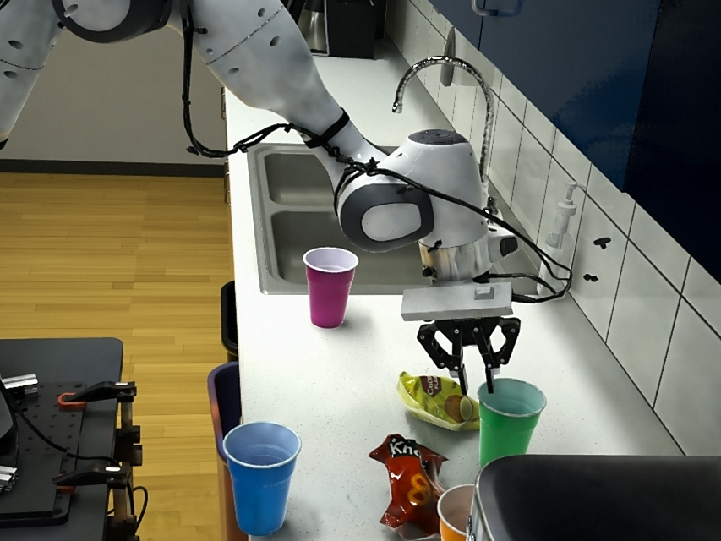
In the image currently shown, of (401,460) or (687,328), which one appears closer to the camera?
(401,460)

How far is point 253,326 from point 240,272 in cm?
20.6

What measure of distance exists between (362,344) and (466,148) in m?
0.560

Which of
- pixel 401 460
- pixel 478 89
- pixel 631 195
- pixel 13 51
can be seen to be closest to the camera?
pixel 631 195

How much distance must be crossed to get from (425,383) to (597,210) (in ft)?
1.749

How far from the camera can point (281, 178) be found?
248.5 centimetres

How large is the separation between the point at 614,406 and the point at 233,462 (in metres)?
0.656

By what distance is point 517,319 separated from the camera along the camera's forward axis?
4.096 ft

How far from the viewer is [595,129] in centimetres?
78.3

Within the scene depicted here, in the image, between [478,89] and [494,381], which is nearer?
[494,381]

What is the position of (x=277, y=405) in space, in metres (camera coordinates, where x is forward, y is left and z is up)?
(1.442, 0.122, -0.200)

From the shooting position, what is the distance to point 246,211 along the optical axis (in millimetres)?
2090

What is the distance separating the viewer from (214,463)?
2677 millimetres

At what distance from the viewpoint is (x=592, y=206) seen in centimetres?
173.9

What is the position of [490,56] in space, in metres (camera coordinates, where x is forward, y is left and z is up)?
(1.080, -0.145, 0.239)

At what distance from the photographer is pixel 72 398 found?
1386 millimetres

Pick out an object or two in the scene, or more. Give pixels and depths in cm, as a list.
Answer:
- purple plastic cup (325, 265): 167.9 cm
- clear pump bottle (566, 208): 174.4 cm
- red snack bag (416, 465): 121.6 cm
- yellow snack bag (441, 396): 140.2 cm
- faucet spout (456, 62): 206.9 cm
- blue plastic cup (273, 459): 121.1 cm

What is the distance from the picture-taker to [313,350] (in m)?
1.591
